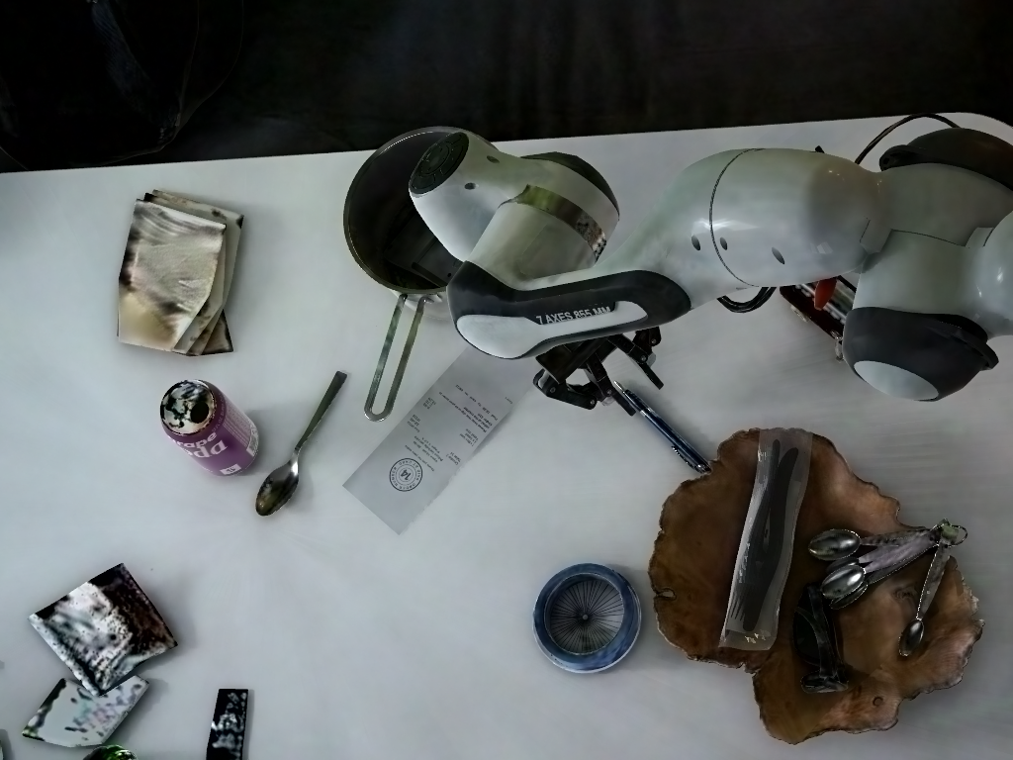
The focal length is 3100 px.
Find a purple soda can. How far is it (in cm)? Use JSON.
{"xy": [212, 425], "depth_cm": 291.7}
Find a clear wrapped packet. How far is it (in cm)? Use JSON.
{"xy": [781, 506], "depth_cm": 282.1}
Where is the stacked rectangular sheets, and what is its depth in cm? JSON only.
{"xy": [163, 294], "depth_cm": 308.5}
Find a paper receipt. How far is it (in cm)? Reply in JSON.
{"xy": [409, 454], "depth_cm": 298.1}
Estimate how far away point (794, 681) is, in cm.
278.2
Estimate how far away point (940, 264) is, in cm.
235.2
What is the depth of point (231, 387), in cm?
305.4
